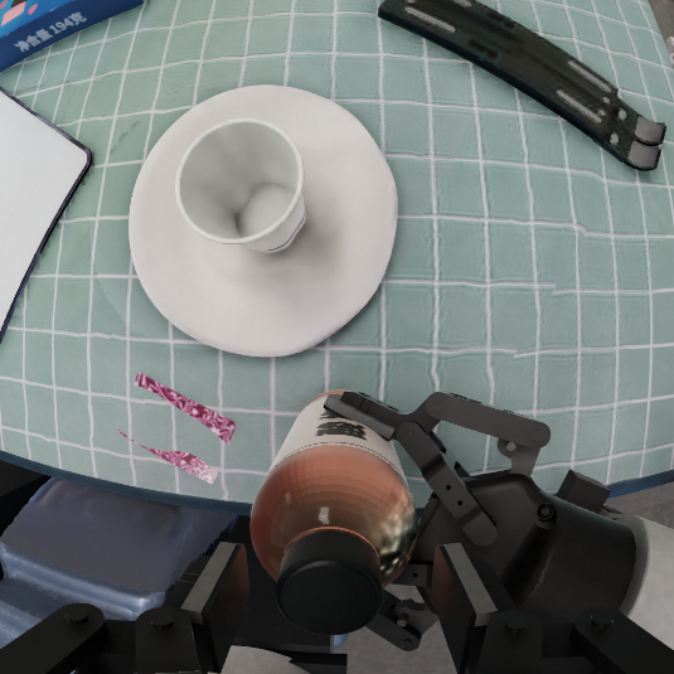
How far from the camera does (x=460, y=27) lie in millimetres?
261

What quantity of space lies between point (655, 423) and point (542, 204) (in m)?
0.217

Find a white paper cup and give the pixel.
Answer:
[245, 185]

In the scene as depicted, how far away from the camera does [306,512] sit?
12.6 cm

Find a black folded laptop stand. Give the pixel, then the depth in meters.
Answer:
[614,121], 0.264 meters

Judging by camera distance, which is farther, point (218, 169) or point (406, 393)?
point (406, 393)

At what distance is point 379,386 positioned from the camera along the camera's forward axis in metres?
0.289

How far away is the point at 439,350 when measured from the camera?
287 millimetres

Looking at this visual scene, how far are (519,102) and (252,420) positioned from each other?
32.5cm

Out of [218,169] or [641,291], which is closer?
[218,169]

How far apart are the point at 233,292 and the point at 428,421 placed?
167mm

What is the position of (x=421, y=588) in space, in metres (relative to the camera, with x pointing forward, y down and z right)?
(0.176, 0.124, 0.040)

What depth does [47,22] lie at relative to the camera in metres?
0.247

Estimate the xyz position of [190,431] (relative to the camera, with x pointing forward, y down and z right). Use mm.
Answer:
(294, 72, -108)

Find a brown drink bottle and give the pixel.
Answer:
[306,484]

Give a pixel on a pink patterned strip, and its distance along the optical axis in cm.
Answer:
(180, 401), 29.2 cm

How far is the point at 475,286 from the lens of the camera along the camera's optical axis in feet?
0.934

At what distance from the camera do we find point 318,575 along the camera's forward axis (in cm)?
10.1

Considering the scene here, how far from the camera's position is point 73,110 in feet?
0.940

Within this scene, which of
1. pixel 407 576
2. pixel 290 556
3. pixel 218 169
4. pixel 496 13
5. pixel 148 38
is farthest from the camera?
pixel 148 38
